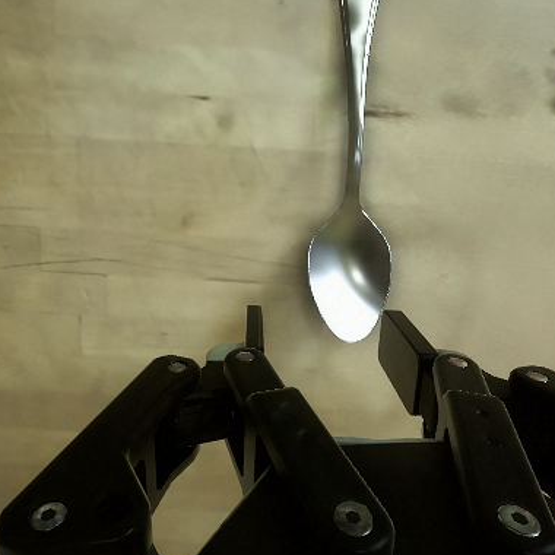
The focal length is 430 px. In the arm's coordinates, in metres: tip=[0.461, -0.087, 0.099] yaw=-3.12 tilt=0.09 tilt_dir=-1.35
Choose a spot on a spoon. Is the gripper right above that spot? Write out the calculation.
Spoon: at (364, 278)
Going straight down, the gripper lands at: (302, 283)
Gap right in the image ≈ 0.029 m
Gap up in the image ≈ 0.006 m
Image right, in the arm's axes = (cos(yaw), sin(yaw)) = (cos(-3.12), sin(-3.12)) = (-1.000, -0.022)
Image up, in the arm's axes = (-sin(yaw), cos(yaw)) = (0.022, -1.000)
Move = gap right × image right + gap up × image up = 0.029 × (-1.000, -0.022) + 0.006 × (0.022, -1.000) = (-0.029, -0.007) m
Goal = tip + move = (0.461, -0.087) + (-0.029, -0.007) = (0.432, -0.094) m
Length of the move = √((-0.029)² + (-0.007)²) = 0.030 m
Lined up (within 0.02 m)? 0.030 ≥ 0.02, so no
